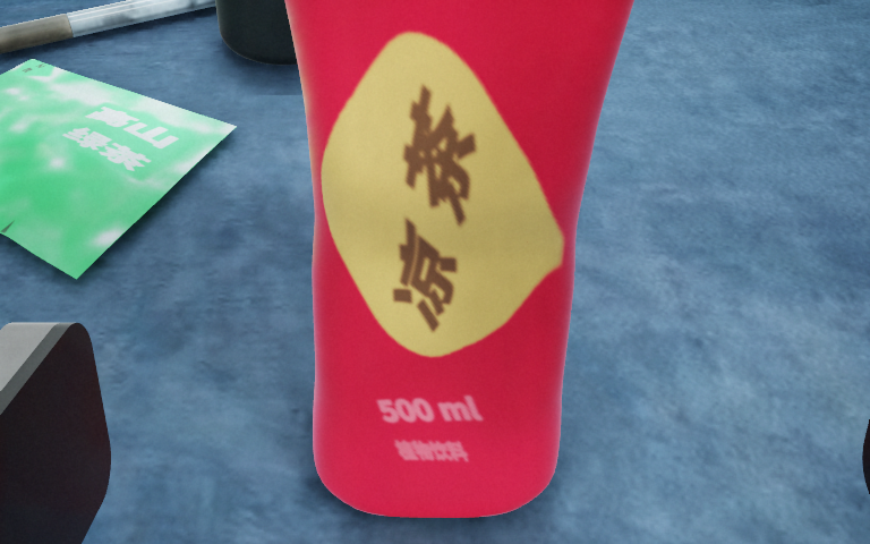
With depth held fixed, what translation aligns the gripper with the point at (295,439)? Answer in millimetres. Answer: left: 43 millimeters, down: 88 millimeters
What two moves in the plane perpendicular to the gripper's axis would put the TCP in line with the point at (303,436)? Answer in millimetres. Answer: left: 41 millimeters, down: 88 millimeters
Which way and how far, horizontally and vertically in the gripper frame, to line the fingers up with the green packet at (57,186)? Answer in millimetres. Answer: left: 134 millimeters, down: 48 millimeters
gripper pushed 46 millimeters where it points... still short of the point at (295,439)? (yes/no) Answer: yes
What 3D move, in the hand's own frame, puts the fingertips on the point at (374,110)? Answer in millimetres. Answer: left: 15 millimeters, up: 18 millimeters, forward: 48 millimeters
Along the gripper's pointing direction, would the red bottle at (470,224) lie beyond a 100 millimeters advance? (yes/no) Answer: no
